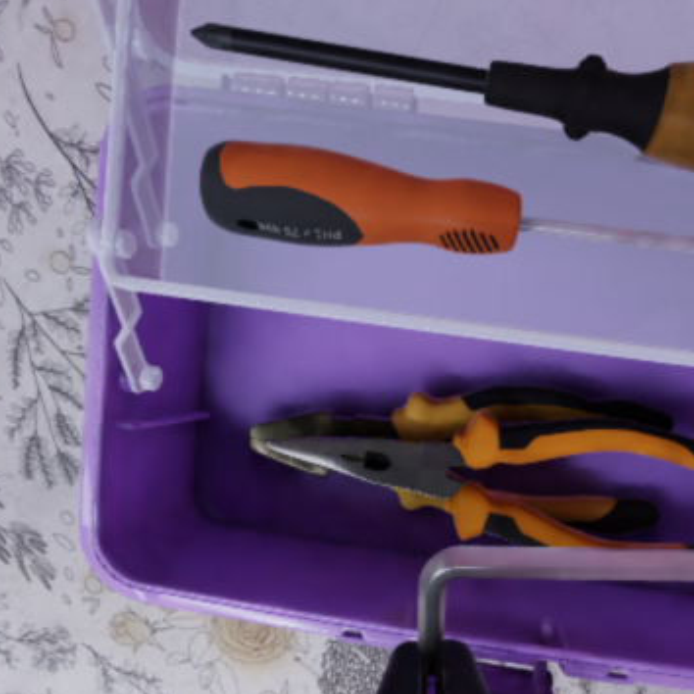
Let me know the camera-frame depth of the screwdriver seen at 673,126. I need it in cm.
about 15 cm
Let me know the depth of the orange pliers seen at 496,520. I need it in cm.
about 20 cm
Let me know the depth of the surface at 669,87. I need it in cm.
about 15 cm
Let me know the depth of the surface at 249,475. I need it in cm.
about 26 cm
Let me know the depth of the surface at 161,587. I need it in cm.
about 19 cm
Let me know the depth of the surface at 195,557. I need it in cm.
about 22 cm
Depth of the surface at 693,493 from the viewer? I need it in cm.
about 23 cm
